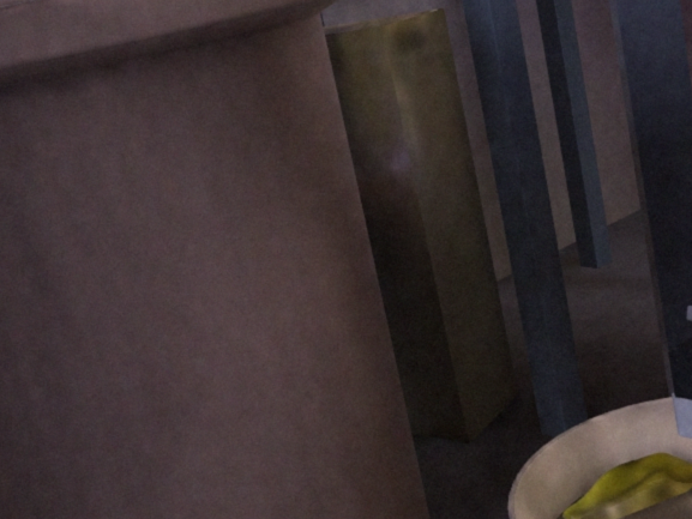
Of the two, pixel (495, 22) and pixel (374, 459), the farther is pixel (495, 22).
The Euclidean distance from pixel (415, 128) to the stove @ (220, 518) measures 16.3 in.
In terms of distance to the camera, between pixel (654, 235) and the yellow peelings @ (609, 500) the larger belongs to pixel (654, 235).
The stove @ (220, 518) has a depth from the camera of 24.6 in.
